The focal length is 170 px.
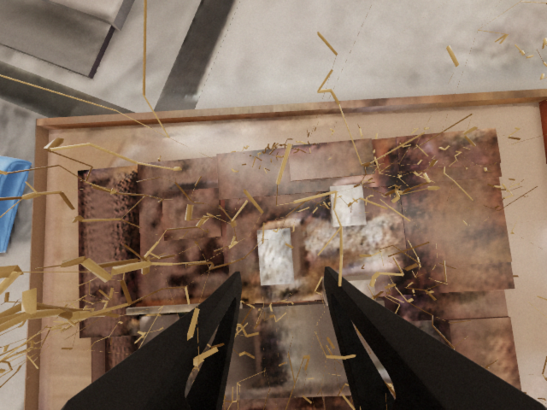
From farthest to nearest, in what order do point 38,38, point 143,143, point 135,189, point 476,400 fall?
point 38,38
point 143,143
point 135,189
point 476,400

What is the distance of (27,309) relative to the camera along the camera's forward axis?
29mm

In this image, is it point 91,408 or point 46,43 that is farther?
point 46,43

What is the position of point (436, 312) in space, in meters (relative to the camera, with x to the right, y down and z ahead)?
(0.160, 0.105, 0.164)

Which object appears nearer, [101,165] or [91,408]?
[91,408]

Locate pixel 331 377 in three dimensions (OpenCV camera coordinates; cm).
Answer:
(5.5, 16.5, 16.1)

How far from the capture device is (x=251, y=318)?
0.547ft

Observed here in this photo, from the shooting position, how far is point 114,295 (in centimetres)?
17.9

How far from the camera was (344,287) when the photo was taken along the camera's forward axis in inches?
3.00

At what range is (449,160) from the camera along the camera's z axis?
0.160 meters

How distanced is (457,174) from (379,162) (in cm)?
7.4

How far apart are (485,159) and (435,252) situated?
10.0 cm

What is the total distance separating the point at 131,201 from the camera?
0.183 meters

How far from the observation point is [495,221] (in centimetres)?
15.8

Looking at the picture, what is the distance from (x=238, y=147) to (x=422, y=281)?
0.790ft

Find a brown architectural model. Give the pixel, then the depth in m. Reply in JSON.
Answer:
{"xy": [154, 237], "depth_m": 0.175}

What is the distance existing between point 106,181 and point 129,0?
0.265m

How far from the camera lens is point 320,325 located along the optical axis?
16.4 centimetres
